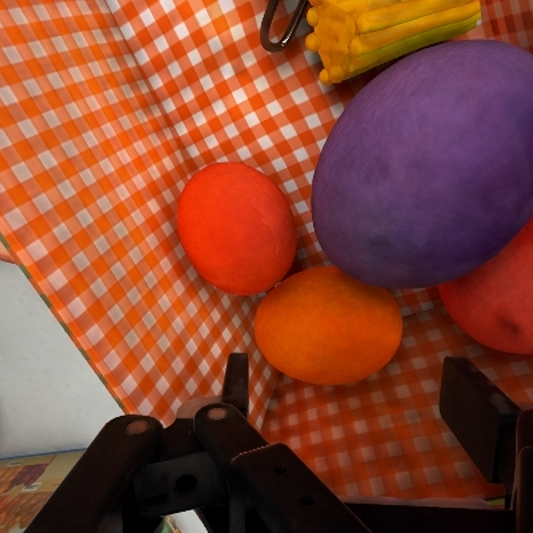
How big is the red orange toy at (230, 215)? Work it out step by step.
Physical size ≈ 5.1 cm
Opposite edges: (206, 166), (267, 289)
Size in pixels = sqrt((267 - 206)^2 + (289 - 166)^2) = 137 px
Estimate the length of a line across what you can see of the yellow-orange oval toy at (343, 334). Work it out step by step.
Physical size ≈ 5.5 cm
Opposite edges: (262, 299), (392, 356)
Size in pixels = sqrt((392 - 262)^2 + (356 - 299)^2) = 142 px
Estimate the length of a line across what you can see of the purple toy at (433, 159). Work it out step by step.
Physical size ≈ 6.2 cm
Opposite edges: (362, 88), (512, 238)
Size in pixels = sqrt((512 - 362)^2 + (238 - 88)^2) = 212 px
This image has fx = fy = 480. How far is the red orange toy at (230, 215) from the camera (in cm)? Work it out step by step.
Distance from the camera = focal length * physical size / size in pixels = 480 * 5.1 / 137 = 17.9 cm
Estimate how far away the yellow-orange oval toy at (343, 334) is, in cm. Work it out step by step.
Distance from the camera = focal length * physical size / size in pixels = 480 * 5.5 / 142 = 18.6 cm
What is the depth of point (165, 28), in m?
0.187
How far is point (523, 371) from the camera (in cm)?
17.5
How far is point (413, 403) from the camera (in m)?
0.186
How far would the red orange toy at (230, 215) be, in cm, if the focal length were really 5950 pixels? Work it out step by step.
Distance from the camera = focal length * physical size / size in pixels = 5950 * 5.1 / 137 = 221.5 cm
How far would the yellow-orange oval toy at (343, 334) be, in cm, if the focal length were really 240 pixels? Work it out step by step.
Distance from the camera = focal length * physical size / size in pixels = 240 * 5.5 / 142 = 9.3 cm
